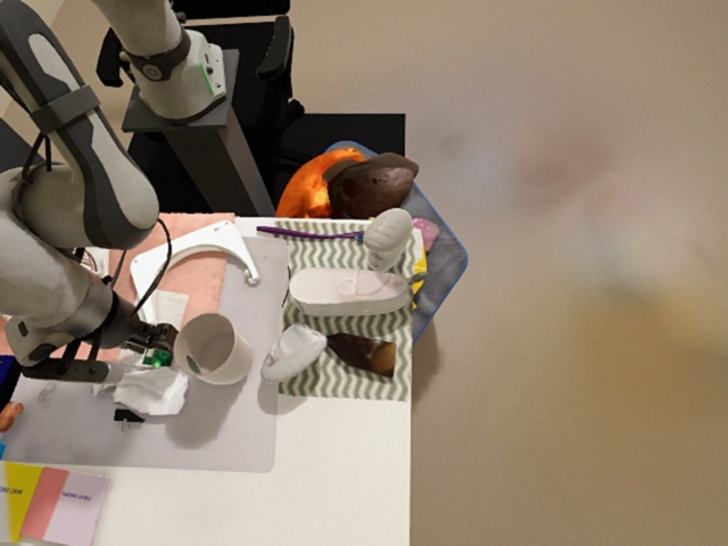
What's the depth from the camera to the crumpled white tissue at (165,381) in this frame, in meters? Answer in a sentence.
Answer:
The scene depth at the crumpled white tissue at (165,381) is 0.718 metres.
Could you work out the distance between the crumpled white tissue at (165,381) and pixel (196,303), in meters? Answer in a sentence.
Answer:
The actual distance between the crumpled white tissue at (165,381) and pixel (196,303) is close to 0.141 metres.
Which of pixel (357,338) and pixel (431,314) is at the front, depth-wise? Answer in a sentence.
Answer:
Between pixel (357,338) and pixel (431,314), the one that comes first in depth is pixel (357,338).
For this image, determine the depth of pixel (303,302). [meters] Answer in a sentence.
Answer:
The photo places pixel (303,302) at a depth of 0.714 metres.
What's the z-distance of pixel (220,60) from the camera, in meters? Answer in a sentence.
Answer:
Relative to the camera, pixel (220,60) sits at a depth of 1.005 metres.
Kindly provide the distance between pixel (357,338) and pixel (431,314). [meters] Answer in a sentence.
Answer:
The straight-line distance between pixel (357,338) and pixel (431,314) is 0.428 metres.
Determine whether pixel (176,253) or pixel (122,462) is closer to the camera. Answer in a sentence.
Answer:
From the camera's viewpoint, the closer of pixel (176,253) and pixel (122,462) is pixel (122,462).
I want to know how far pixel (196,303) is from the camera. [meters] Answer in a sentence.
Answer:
The scene depth at pixel (196,303) is 0.788 metres.
